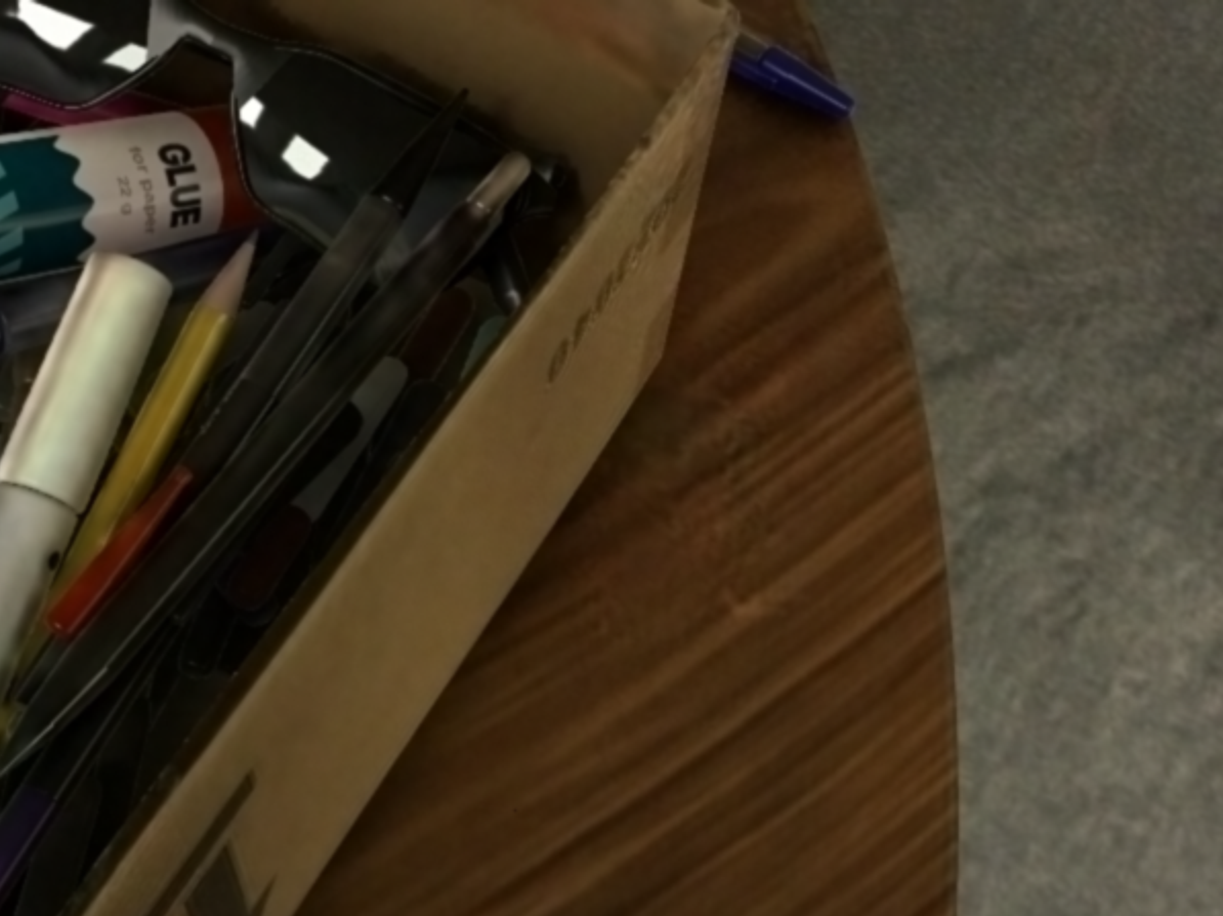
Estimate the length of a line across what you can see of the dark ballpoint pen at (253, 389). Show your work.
Actual size ≈ 13.0 cm
Edge pixels: (14, 704), (450, 132)
Size in the image = √((450 - 14)² + (704 - 132)²) = 719 px
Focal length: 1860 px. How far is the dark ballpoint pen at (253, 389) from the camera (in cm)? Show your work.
Distance = focal length · actual size / size in the image = 1860 · 13.0 / 719 = 33.6 cm
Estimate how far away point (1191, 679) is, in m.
0.950
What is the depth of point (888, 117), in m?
1.086
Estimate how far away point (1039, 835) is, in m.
0.899
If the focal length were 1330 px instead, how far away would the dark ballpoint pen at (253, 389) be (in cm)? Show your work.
Distance = focal length · actual size / size in the image = 1330 · 13.0 / 719 = 24.0 cm
